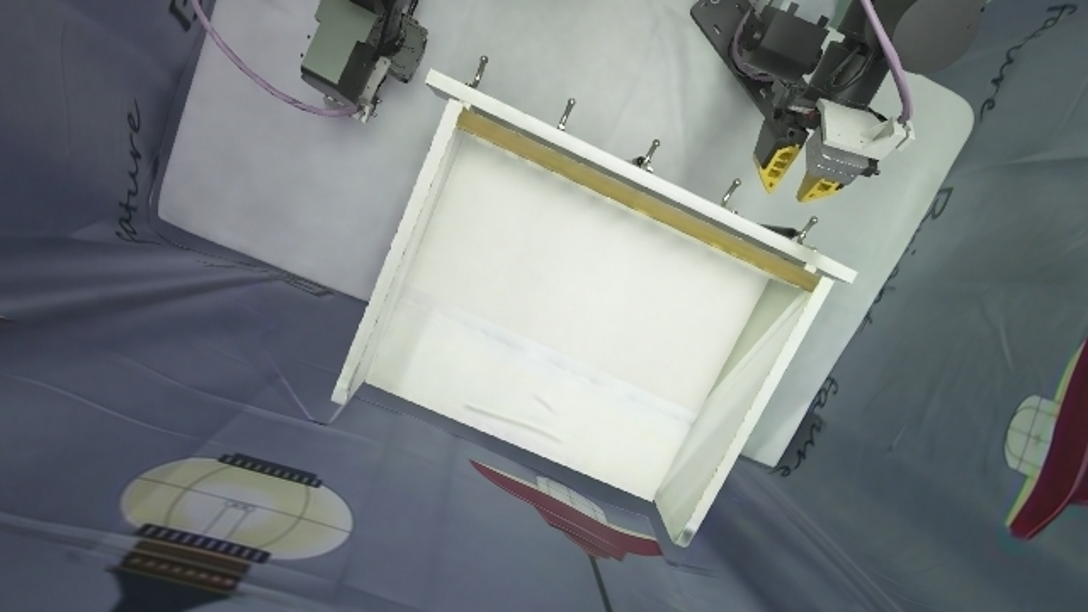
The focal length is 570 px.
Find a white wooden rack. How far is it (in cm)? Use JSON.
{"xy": [663, 298], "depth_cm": 53.0}
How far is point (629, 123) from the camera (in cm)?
81.5
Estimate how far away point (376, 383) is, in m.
0.530
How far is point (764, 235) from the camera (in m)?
0.468
